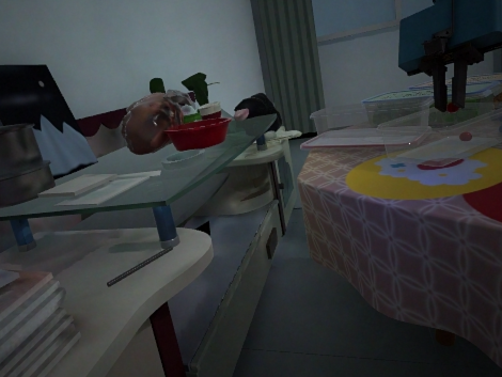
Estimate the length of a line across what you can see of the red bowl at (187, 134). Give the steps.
True size ≈ 14.5 cm
Opposite edges: (170, 140), (227, 129)
Size in pixels = sqrt((227 - 170)^2 + (140 - 129)^2) = 58 px
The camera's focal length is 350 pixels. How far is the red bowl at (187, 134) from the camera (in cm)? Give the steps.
Distance = focal length * true size / size in pixels = 350 * 14.5 / 58 = 87.5 cm
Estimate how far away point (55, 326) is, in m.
0.422
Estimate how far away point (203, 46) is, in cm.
216.1
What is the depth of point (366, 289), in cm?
43.3
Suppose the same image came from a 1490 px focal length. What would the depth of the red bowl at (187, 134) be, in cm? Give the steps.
Distance = focal length * true size / size in pixels = 1490 * 14.5 / 58 = 372.5 cm
